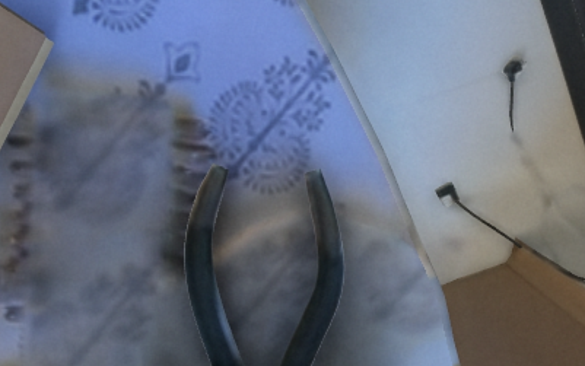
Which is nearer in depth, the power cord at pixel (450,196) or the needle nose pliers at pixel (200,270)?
needle nose pliers

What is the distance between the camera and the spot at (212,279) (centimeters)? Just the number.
14.6

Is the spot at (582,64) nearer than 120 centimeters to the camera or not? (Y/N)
Y.

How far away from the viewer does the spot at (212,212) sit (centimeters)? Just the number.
14.5

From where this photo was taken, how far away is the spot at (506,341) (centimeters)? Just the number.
66.8

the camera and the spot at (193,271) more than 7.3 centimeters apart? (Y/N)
Y.

